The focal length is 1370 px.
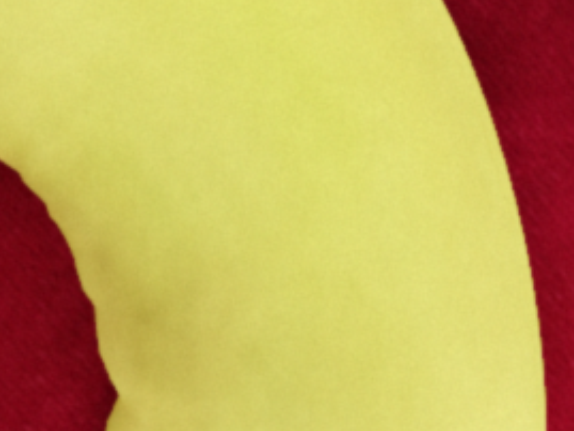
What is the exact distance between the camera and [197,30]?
4.98 inches

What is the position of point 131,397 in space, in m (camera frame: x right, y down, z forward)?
(-0.016, 0.019, 0.143)

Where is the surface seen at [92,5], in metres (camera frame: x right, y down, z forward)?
(-0.017, -0.019, 0.126)

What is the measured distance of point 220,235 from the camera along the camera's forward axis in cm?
13.0

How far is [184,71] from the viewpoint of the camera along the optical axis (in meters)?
0.127

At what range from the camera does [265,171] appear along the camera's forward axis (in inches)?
5.03

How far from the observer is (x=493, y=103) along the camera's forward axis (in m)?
0.177

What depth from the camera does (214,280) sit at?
13.1 centimetres

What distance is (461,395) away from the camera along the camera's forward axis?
13.5cm

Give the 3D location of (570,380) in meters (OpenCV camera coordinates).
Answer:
(0.038, 0.022, 0.182)

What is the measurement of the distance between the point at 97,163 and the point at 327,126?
0.022m

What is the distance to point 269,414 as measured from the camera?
131mm

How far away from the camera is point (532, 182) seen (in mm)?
179
